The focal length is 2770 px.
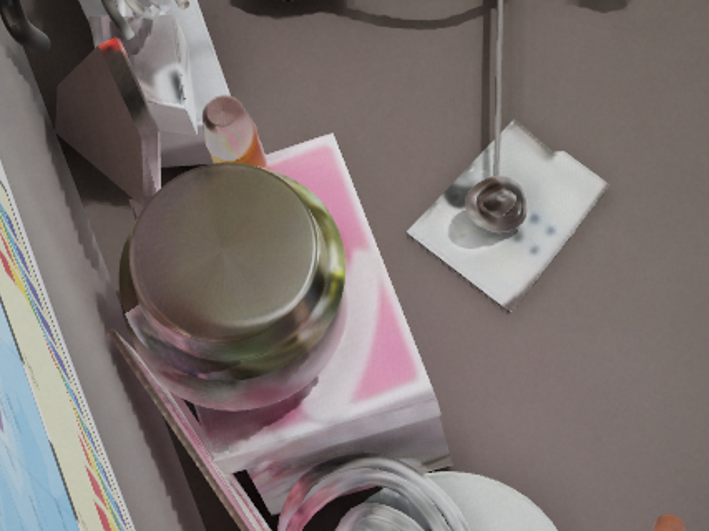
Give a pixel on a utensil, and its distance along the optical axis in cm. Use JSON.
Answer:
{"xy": [484, 206], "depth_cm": 93.3}

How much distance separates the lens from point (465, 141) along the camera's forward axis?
37.73 inches

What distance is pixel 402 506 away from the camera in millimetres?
876

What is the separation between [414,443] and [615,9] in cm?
18.3

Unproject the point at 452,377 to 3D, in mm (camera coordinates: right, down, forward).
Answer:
(33, 38, 931)

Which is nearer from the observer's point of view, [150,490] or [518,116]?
[150,490]

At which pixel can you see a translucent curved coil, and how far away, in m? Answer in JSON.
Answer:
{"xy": [294, 506], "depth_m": 0.873}

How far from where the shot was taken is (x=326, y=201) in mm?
873

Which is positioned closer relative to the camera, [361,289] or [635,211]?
[361,289]

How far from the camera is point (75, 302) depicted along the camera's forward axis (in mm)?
757

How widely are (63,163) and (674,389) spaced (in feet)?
0.730

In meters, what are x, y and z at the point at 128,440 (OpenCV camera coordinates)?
(-0.061, 0.047, 0.749)

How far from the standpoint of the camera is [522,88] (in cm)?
96.3

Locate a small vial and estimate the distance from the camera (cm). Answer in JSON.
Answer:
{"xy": [244, 146], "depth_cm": 84.8}

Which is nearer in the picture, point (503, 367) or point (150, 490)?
point (150, 490)

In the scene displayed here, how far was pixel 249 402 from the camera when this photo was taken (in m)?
0.832

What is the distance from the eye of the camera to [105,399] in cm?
72.7

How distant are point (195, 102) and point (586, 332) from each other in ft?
0.502

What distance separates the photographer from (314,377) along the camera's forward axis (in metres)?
0.838
